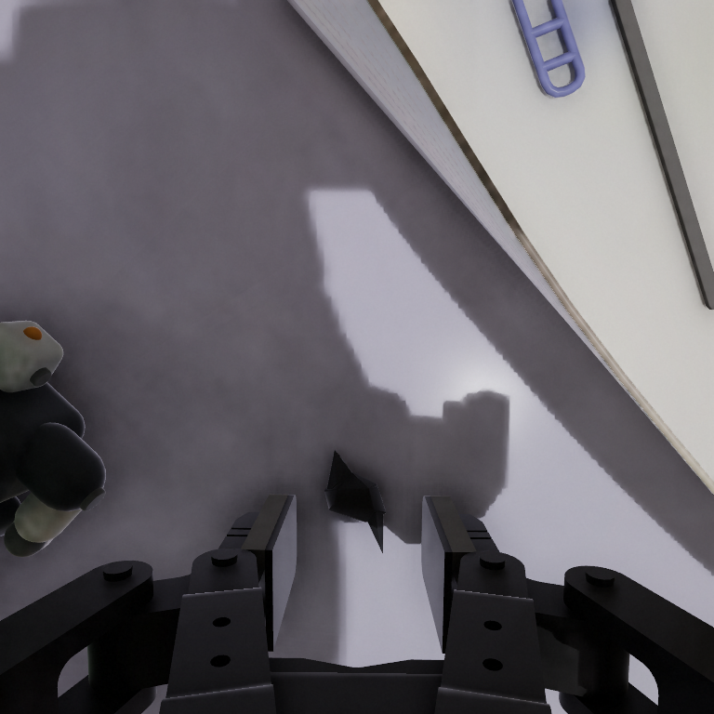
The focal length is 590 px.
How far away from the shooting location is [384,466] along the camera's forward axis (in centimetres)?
16.6

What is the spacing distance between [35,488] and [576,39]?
0.167m

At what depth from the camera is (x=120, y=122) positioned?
15.4 centimetres

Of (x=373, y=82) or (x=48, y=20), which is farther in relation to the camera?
(x=48, y=20)

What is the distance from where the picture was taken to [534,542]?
0.554 feet

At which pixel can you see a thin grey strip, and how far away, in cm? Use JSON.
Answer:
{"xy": [671, 163], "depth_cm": 15.1}

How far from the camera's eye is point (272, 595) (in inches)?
4.76

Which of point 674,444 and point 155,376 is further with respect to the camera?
point 155,376

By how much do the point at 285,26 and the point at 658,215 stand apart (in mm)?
109

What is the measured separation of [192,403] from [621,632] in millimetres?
116

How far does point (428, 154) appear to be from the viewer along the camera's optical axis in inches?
5.48

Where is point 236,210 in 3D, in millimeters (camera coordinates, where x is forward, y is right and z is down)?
(157, -32, -39)

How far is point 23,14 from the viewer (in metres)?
0.150

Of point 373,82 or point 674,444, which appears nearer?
point 674,444

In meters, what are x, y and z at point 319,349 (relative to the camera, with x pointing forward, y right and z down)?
(0.161, -0.010, -0.002)

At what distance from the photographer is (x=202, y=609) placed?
0.086 m

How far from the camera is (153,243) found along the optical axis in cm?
15.8

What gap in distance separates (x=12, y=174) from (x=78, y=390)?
60 mm
